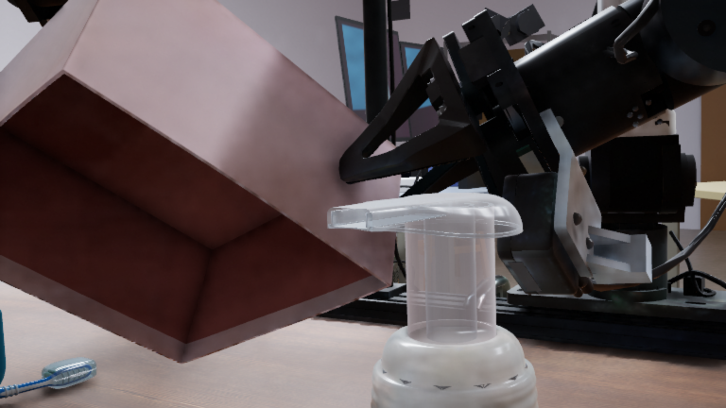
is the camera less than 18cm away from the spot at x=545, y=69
No.
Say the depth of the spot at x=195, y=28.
Somewhere near 33.9cm.
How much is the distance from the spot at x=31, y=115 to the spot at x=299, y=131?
It comes to 18.4cm.
